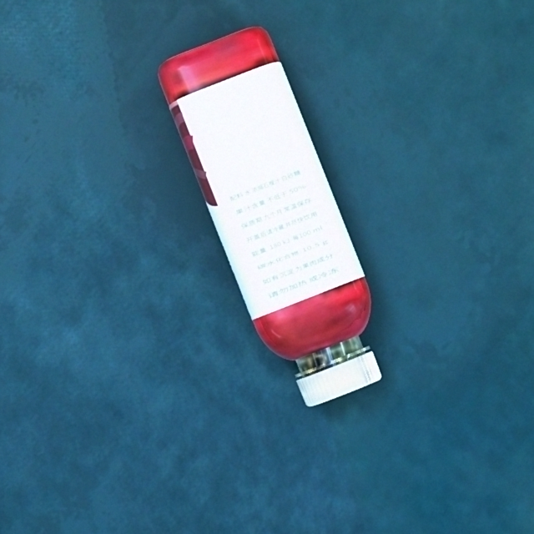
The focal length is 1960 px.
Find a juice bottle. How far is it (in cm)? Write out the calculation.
Position in the image: (289, 305)
Edge pixels: (215, 226), (327, 182)
Size in pixels = sqrt((327 - 215)^2 + (226 - 182)^2) = 120 px
Real size: about 5.8 cm
Depth = focal length * real size / size in pixels = 1960 * 5.8 / 120 = 94.7 cm
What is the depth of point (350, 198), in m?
0.990
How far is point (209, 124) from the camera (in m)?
0.934
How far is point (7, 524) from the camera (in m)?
0.983
